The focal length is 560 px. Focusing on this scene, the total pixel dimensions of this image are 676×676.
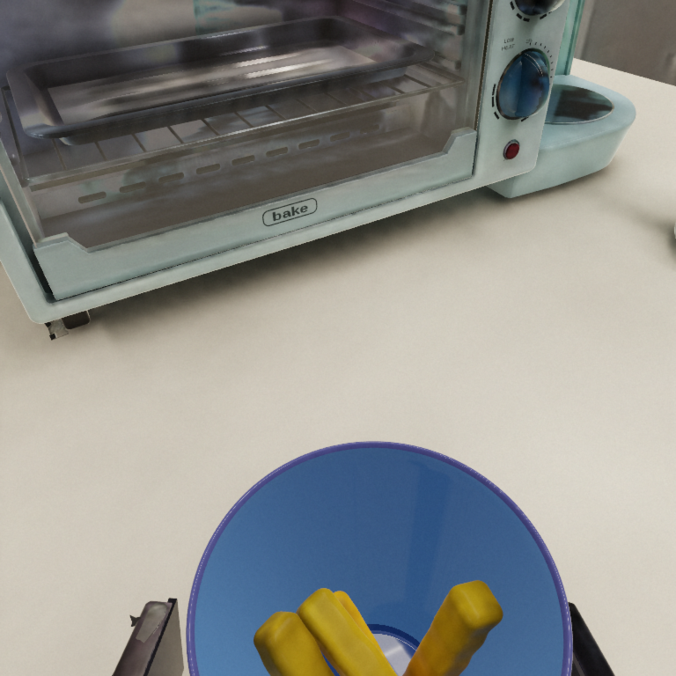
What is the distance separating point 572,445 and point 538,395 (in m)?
0.03

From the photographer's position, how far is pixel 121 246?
0.27 metres

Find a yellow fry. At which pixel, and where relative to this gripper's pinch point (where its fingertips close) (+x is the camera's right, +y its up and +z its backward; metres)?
(287, 646), offset (-0.018, -0.012, 0.003)

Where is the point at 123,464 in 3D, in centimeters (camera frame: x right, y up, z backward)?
(-9.2, -5.4, -24.1)

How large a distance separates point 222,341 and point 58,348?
0.288 ft

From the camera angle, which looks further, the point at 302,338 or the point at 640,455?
the point at 302,338

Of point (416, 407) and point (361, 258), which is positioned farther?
point (361, 258)

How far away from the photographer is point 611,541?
207mm

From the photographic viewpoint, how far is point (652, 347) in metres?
0.28

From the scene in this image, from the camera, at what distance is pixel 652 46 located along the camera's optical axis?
1.05 meters

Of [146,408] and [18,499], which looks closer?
[18,499]

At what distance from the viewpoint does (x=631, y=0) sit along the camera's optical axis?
3.482ft

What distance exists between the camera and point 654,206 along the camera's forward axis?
15.41 inches

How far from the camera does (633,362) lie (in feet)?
0.91

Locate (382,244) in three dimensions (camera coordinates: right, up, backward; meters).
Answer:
(0.029, 0.061, -0.367)

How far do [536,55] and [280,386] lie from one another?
22.9 centimetres

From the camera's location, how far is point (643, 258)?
1.130 ft

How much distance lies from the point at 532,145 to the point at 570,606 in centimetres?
30.5
